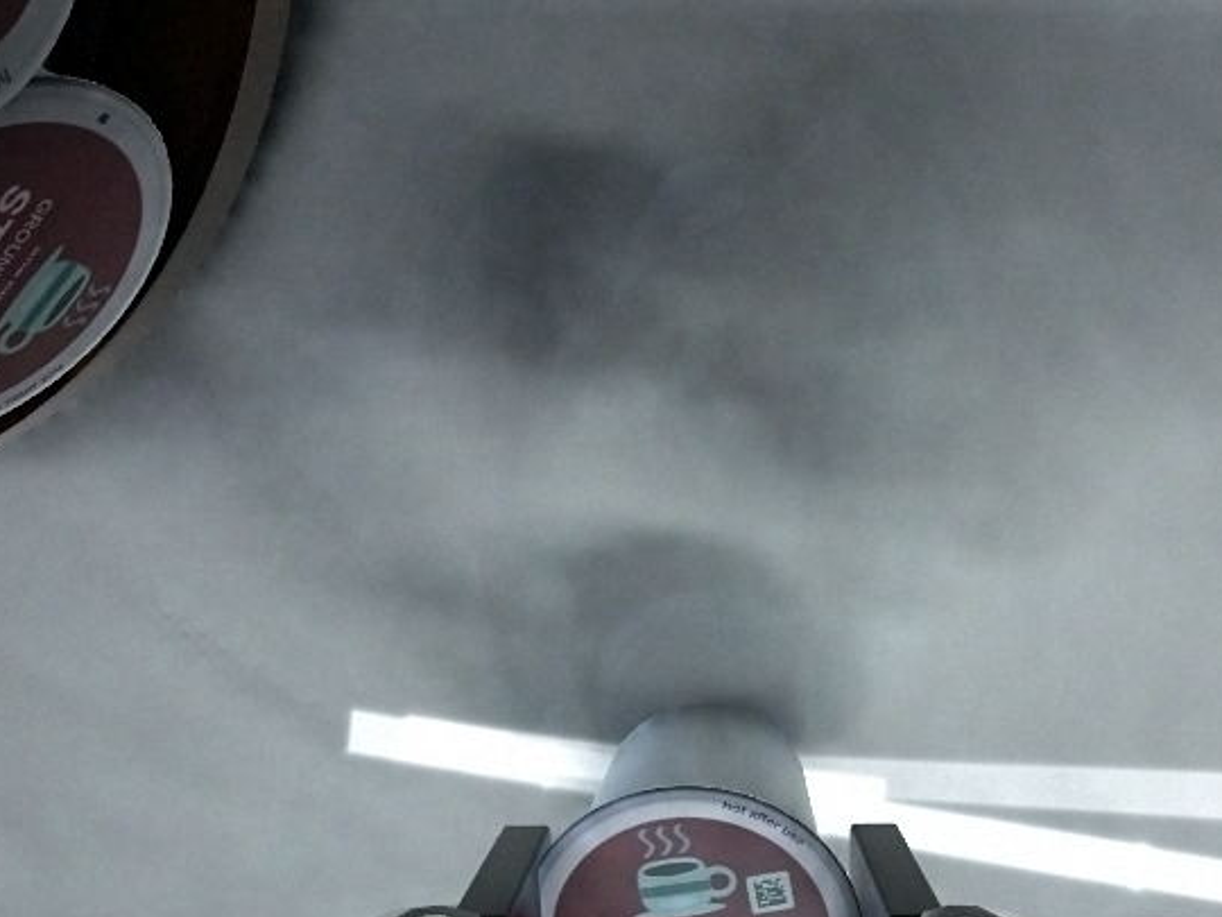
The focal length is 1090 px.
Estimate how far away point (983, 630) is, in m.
0.19
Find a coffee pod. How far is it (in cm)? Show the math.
Location: (648, 913)
Opposite edges: (540, 895), (852, 888)
Apparent size = sqrt((852 - 540)^2 + (895 - 888)^2) = 312 px
True size ≈ 4.5 cm
Distance = focal length * true size / apparent size = 1090 * 4.5 / 312 = 15.7 cm
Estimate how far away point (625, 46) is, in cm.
15.8
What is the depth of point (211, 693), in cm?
19.2
